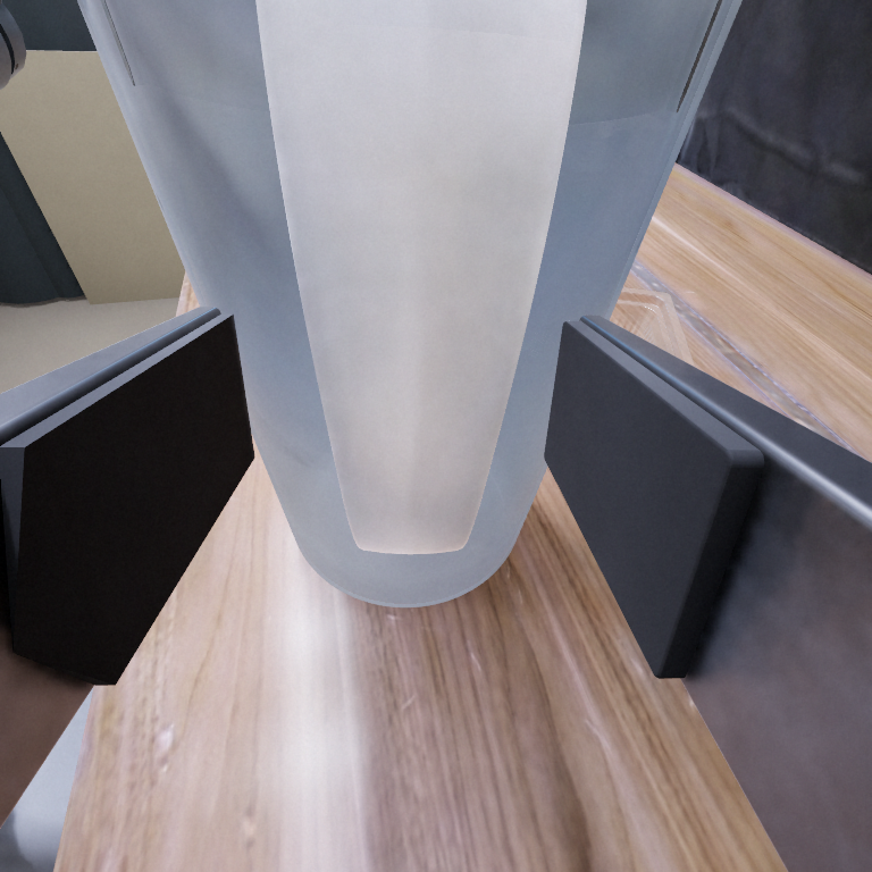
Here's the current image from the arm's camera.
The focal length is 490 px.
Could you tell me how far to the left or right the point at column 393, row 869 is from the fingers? 0.009 meters to the left
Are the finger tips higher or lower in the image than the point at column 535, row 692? higher
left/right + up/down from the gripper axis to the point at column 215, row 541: 0.112 meters to the left / 0.139 meters down
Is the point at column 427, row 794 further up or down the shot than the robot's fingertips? down
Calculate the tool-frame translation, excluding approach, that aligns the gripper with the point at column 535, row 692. 0.055 meters to the right / 0.173 meters down
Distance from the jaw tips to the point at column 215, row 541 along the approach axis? 0.137 meters
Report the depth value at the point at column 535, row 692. 0.225 meters
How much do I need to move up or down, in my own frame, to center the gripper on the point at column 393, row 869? 0.191 meters down
